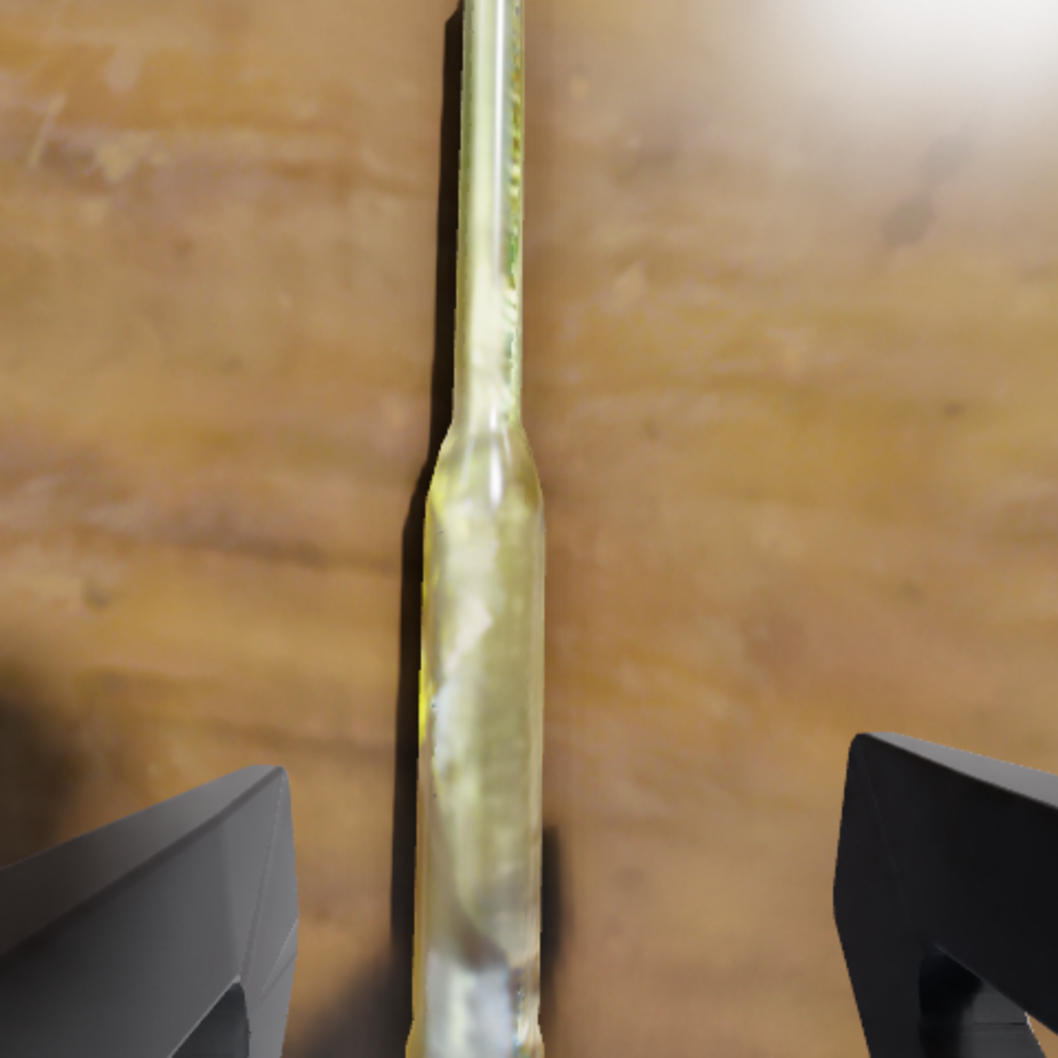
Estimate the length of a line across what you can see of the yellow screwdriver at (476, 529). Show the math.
Actual size ≈ 1.2 cm
Edges: (423, 529), (543, 529)
Size in the image = 543 − 423 = 120 px
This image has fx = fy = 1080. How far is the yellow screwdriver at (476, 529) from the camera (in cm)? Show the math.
Distance = focal length × actual size ÷ size in the image = 1080 × 1.2 ÷ 120 = 10.8 cm
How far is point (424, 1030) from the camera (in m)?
0.109
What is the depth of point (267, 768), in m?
0.070
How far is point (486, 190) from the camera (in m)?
0.103
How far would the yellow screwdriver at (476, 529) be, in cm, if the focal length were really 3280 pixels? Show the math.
Distance = focal length × actual size ÷ size in the image = 3280 × 1.2 ÷ 120 = 32.8 cm
